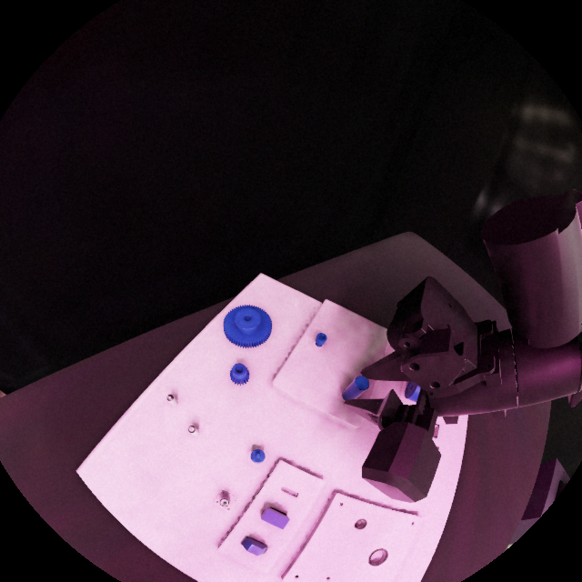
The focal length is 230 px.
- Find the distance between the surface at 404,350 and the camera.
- That's 11.1 centimeters.
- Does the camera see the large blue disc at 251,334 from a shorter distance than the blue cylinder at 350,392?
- No.
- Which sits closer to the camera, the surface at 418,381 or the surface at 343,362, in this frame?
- The closer one is the surface at 418,381.
